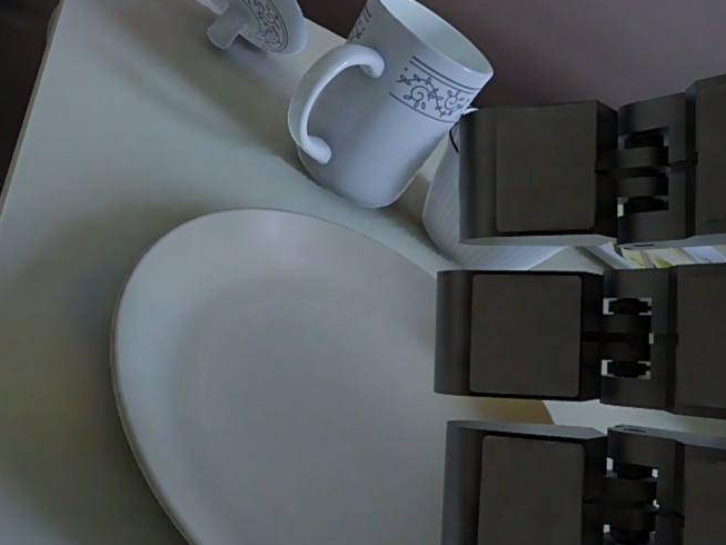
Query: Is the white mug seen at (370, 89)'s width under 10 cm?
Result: No
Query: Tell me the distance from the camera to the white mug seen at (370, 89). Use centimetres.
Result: 33.4 cm
